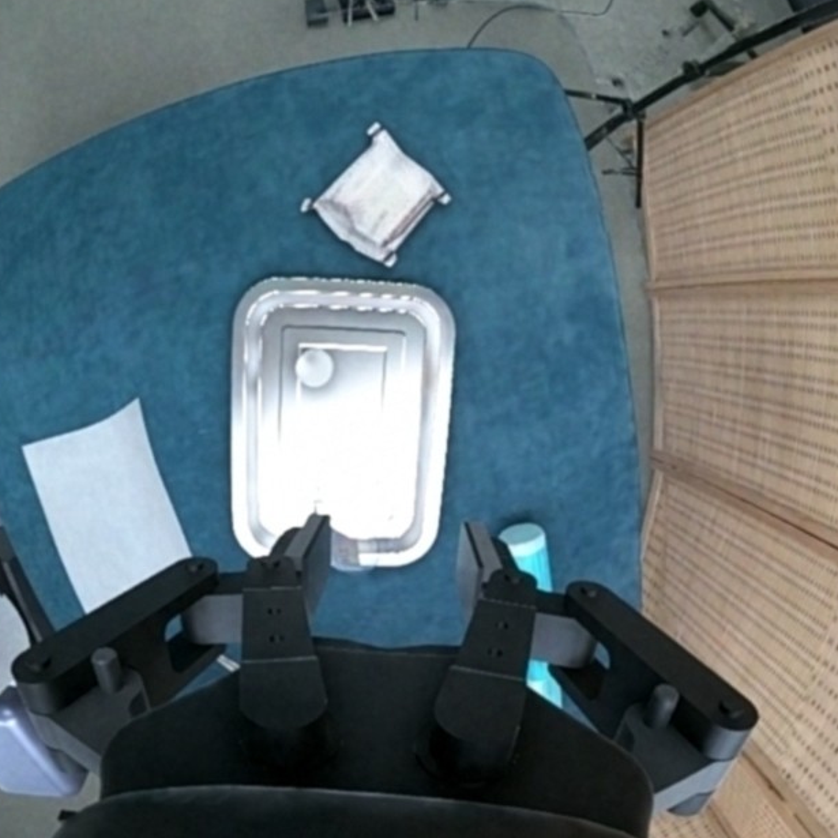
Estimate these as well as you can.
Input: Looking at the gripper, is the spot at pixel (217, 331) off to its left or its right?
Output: Left
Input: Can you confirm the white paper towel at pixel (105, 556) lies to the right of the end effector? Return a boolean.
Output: False
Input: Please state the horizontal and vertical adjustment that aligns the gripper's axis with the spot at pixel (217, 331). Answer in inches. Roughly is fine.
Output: 7 inches to the left, then 3 inches up
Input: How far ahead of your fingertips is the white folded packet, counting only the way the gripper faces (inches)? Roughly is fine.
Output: 10 inches
